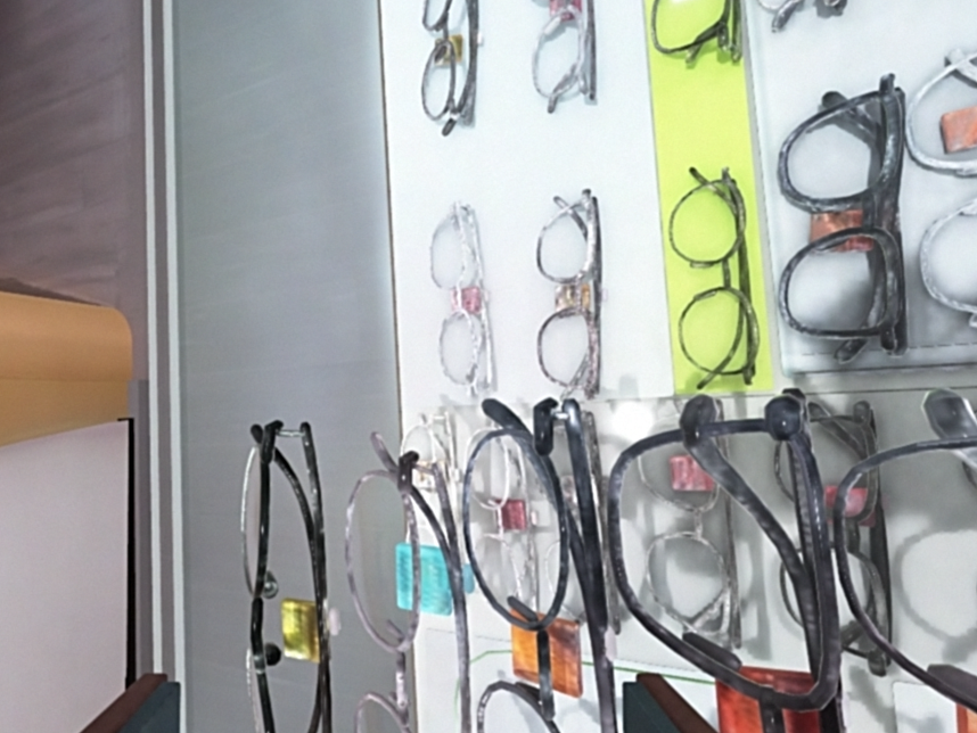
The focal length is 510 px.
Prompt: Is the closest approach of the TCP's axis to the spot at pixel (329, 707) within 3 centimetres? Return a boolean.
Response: false

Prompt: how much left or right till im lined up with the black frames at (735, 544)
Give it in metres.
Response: 0.079 metres right

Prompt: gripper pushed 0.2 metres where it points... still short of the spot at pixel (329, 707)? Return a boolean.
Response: false

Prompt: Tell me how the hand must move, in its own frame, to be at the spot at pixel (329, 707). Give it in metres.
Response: 0.028 metres left, 0.050 metres down, 0.078 metres forward

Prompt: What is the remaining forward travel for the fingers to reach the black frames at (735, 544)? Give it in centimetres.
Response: 1.7 centimetres

